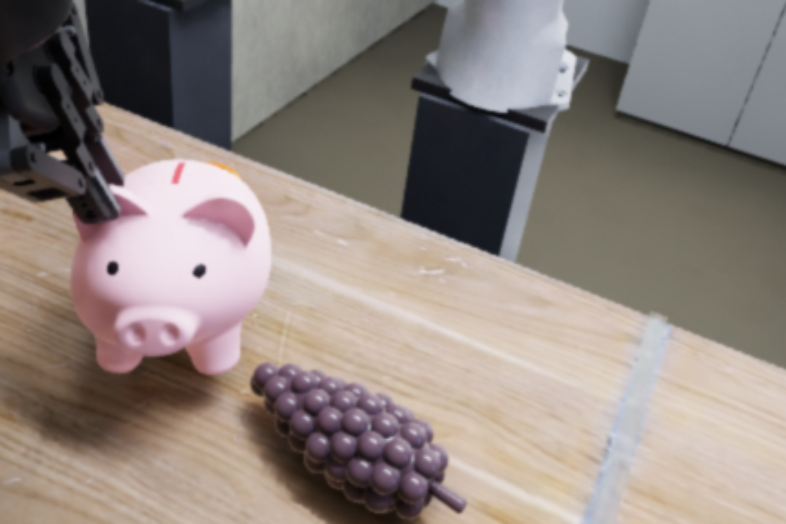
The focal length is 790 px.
Could you work out the distance between the pink piggy bank at <173, 253> and the dark purple toy grapes at <379, 468>? Approx. 17.0 centimetres
how long the dark purple toy grapes at <379, 468> in real life Approx. 15.7 centimetres
Can you estimate how wide the dark purple toy grapes at <379, 468> actually is? Approx. 6.2 centimetres
